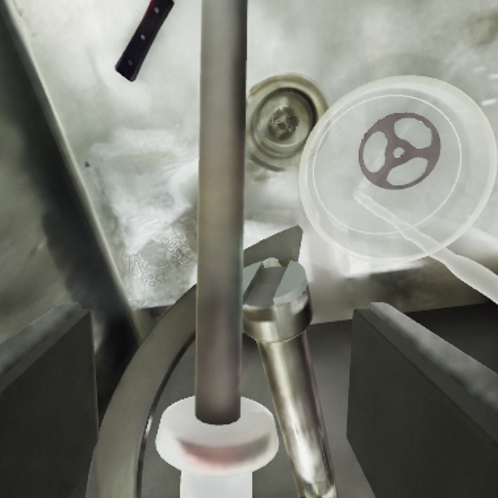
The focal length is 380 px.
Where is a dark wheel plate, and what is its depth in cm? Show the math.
Location: (384, 124)
Edge pixels: (373, 124), (425, 177)
Size in pixels = √((425 - 373)² + (177 - 124)²) = 74 px
Real size ≈ 9.7 cm
Depth = focal length × real size / size in pixels = 380 × 9.7 / 74 = 49.8 cm
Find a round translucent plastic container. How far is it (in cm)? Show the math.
Location: (333, 147)
Edge pixels: (333, 105), (462, 233)
Size in pixels = √((462 - 333)² + (233 - 105)²) = 182 px
Real size ≈ 22.2 cm
Depth = focal length × real size / size in pixels = 380 × 22.2 / 182 = 46.4 cm
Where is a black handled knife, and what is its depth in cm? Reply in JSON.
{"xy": [138, 42], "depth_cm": 47.8}
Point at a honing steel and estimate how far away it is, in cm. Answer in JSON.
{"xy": [226, 460], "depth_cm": 8.2}
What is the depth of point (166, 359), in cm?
32.5
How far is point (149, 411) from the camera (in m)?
0.301
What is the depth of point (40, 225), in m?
0.487
